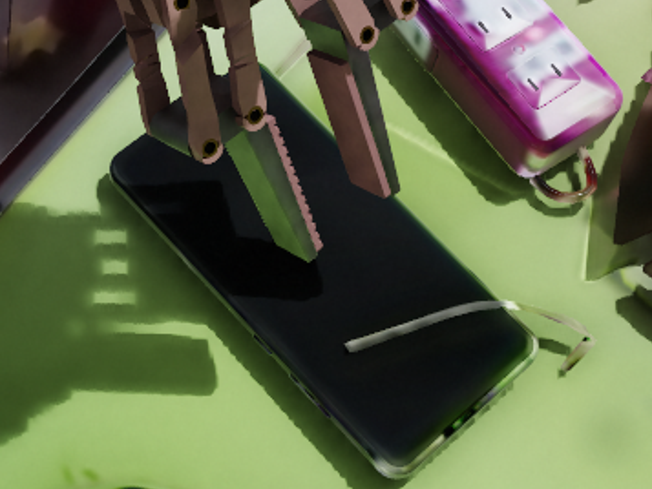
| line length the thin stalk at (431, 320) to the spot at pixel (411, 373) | 2.2 cm |
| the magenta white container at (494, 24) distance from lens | 54.3 cm |
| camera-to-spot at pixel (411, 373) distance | 48.9 cm |
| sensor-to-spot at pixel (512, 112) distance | 52.8 cm |
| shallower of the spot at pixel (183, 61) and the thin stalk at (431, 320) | the spot at pixel (183, 61) |
